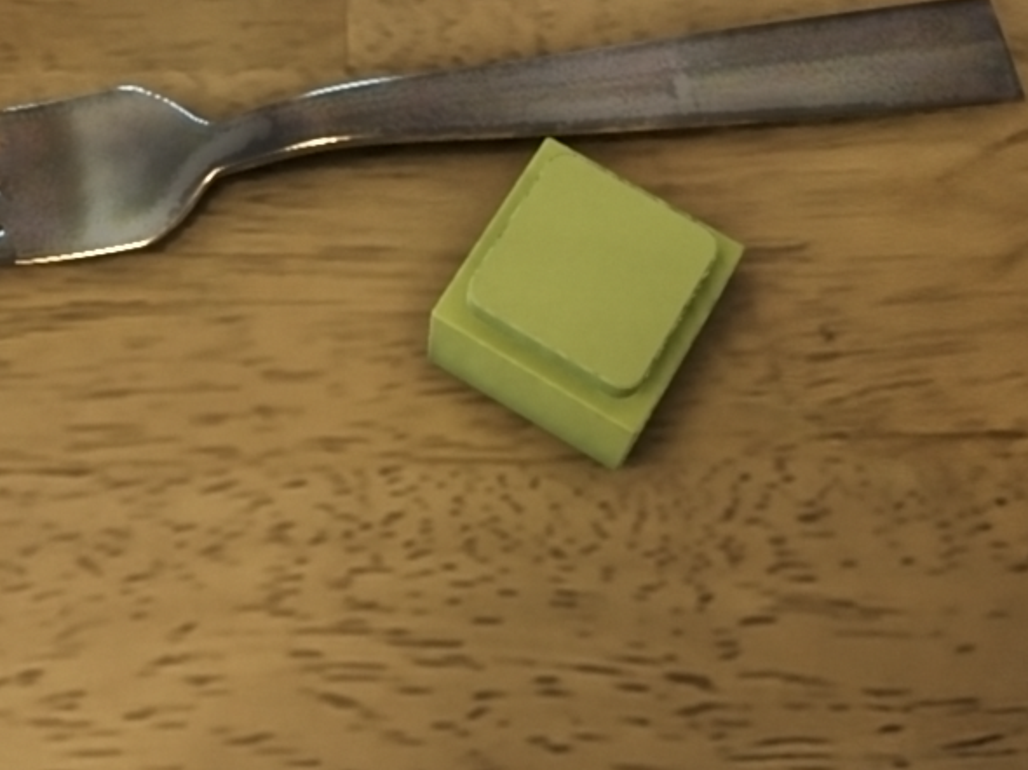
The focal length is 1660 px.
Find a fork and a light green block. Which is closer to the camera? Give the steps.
Fork: at (65, 161), depth ~ 25.1 cm
Light green block: at (567, 239), depth ~ 22.5 cm
Comparison: 22.5 < 25.1
Closer to the camera: light green block
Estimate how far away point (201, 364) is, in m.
0.241
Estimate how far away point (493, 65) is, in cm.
25.3
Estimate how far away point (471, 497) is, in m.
0.234
